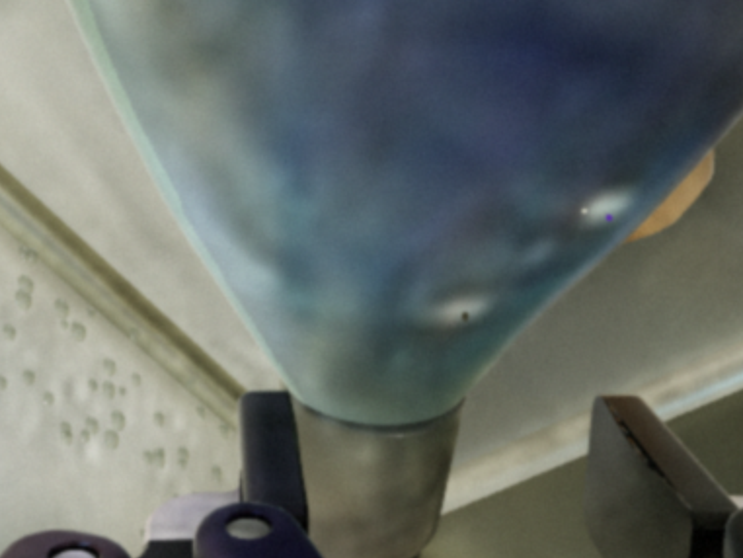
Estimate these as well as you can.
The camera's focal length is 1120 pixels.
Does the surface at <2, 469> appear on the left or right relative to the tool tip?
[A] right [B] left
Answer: B
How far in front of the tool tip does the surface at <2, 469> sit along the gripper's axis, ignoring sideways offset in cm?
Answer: 1.6 centimetres
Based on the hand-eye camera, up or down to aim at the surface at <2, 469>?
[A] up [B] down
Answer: B
